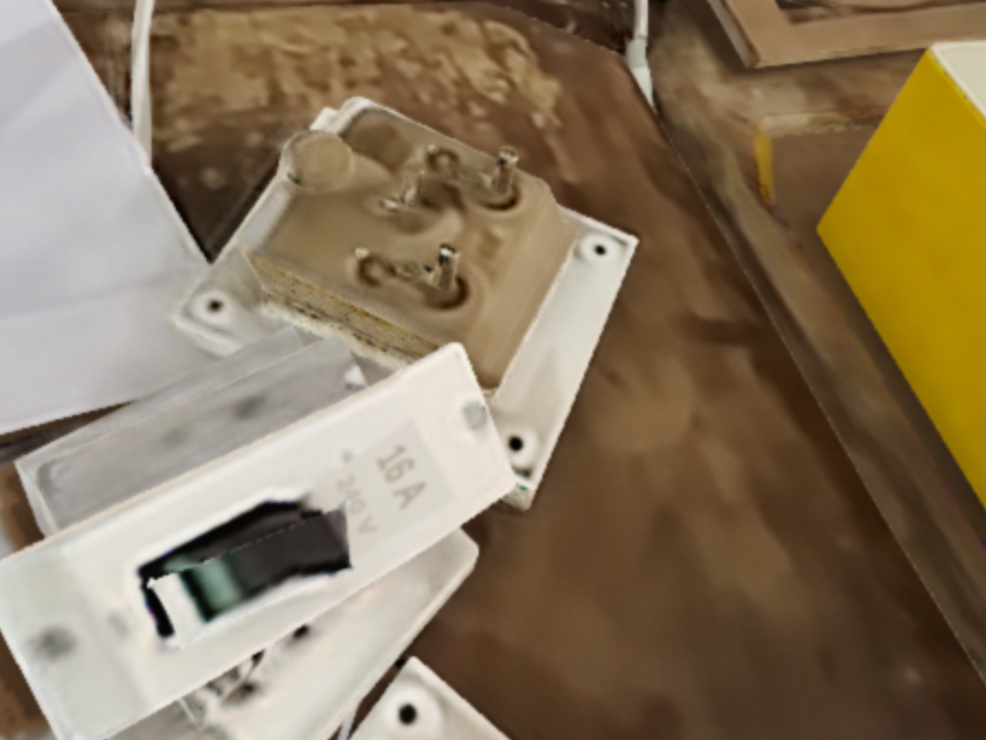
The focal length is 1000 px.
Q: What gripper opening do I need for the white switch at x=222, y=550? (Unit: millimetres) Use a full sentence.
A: The breadth of the white switch at x=222, y=550 is about 34 mm.
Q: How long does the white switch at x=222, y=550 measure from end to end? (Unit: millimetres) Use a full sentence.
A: Judging from the image, the white switch at x=222, y=550 is about 67 mm long.
